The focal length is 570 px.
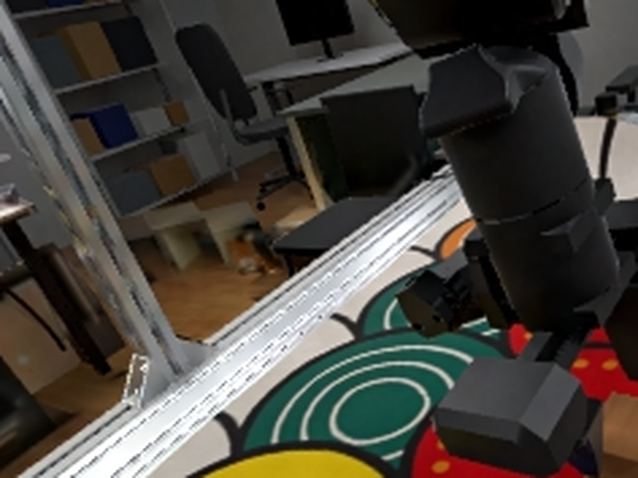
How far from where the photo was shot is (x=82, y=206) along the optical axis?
56.7 cm

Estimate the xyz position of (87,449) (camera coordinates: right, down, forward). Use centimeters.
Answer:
(-19.2, 19.4, 57.0)

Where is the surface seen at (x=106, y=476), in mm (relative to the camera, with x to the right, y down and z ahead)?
(-162, 201, 519)

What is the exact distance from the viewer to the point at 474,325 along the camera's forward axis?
52.9 centimetres

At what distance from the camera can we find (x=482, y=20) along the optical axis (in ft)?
0.679

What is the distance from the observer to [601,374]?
0.398 meters

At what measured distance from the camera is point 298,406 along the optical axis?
0.510 m

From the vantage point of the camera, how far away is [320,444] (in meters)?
0.450

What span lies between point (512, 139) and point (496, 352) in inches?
12.16

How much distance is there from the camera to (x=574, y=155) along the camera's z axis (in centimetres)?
22.1

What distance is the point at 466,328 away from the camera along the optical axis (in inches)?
20.85

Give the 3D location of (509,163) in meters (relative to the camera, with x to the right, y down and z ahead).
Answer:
(0.077, -0.030, 0.218)

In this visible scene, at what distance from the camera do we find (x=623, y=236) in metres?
0.283
